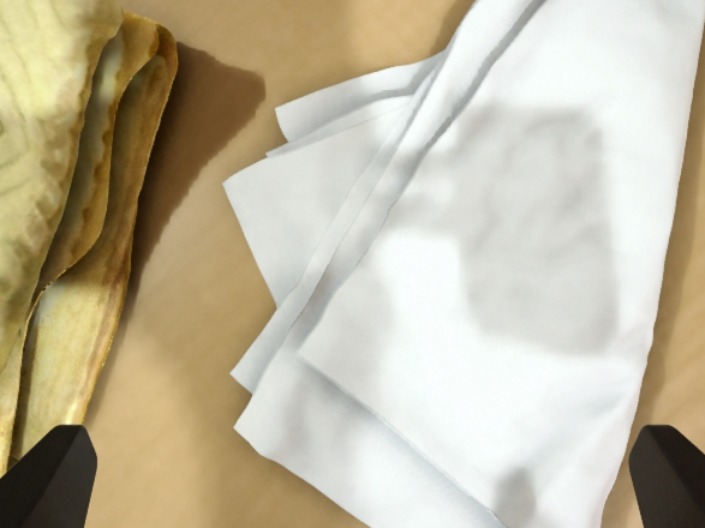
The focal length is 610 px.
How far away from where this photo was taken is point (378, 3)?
23.5 centimetres

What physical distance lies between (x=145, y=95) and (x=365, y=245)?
0.335ft

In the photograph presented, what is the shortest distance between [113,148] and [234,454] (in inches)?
4.95

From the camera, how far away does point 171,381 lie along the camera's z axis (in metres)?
0.234

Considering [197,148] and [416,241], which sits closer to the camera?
[416,241]

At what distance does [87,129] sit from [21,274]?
0.186ft

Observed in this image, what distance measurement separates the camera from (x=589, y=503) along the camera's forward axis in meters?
0.190

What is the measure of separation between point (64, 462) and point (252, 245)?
15.0cm

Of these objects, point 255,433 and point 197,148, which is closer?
point 255,433

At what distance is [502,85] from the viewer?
0.207 meters

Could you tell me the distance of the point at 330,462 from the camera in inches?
8.40

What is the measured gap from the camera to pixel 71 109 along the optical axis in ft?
0.646

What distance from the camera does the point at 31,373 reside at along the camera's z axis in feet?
0.767

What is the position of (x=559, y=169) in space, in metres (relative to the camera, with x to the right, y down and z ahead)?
(0.069, -0.032, 0.203)

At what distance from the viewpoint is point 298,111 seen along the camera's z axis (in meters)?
0.228

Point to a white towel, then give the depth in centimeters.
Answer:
(470, 251), 21.0 centimeters

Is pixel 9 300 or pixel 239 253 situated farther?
pixel 239 253

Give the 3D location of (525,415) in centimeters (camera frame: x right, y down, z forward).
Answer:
(5.7, 5.0, 20.2)
